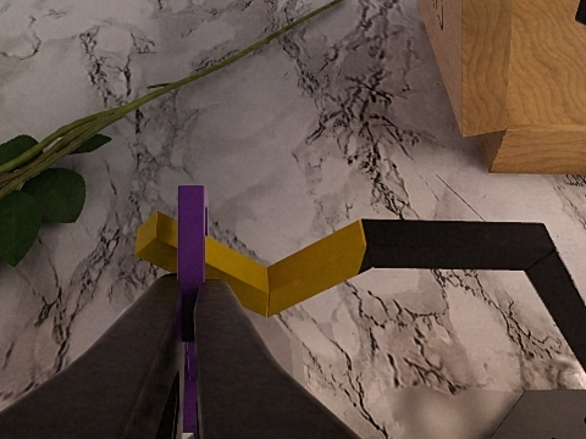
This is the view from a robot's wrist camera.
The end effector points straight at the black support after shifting 1.7 in to the right and 0.3 in up.
